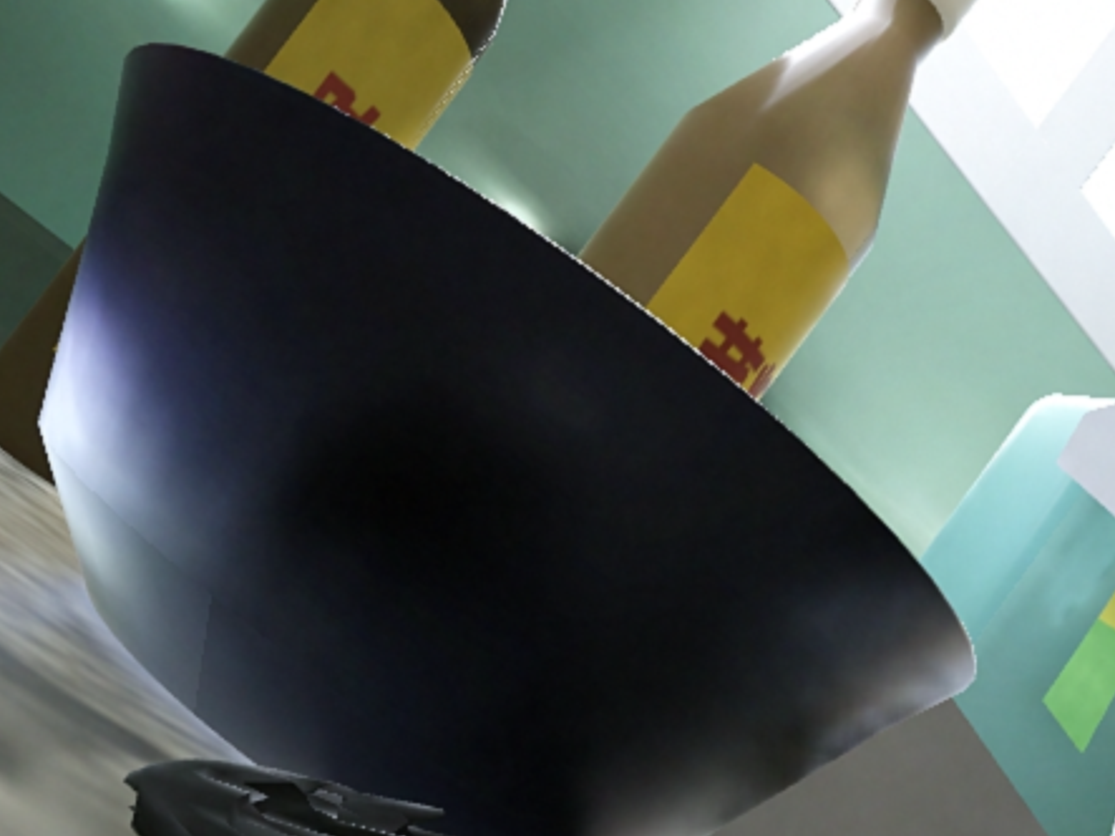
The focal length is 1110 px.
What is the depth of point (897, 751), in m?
0.30
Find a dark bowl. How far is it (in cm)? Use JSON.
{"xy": [567, 605], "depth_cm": 15.7}
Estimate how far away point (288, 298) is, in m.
0.16
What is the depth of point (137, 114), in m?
0.18
